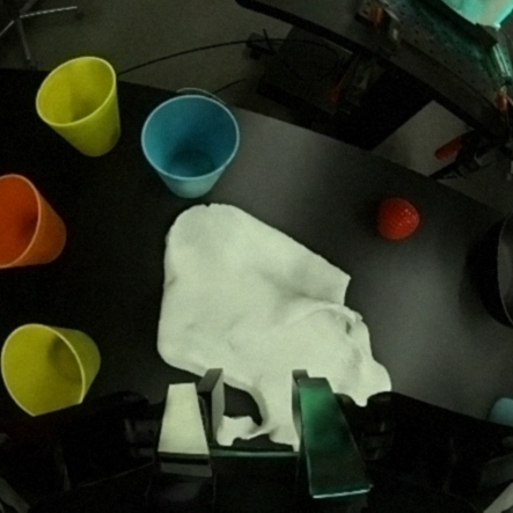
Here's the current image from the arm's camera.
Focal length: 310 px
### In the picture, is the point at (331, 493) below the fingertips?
Yes.

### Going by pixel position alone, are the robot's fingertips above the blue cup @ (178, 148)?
No.

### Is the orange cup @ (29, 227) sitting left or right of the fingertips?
Left.

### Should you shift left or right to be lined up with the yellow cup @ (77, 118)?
Left.

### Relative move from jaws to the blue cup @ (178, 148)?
Left: 8.2cm; up: 18.7cm; forward: 14.8cm.

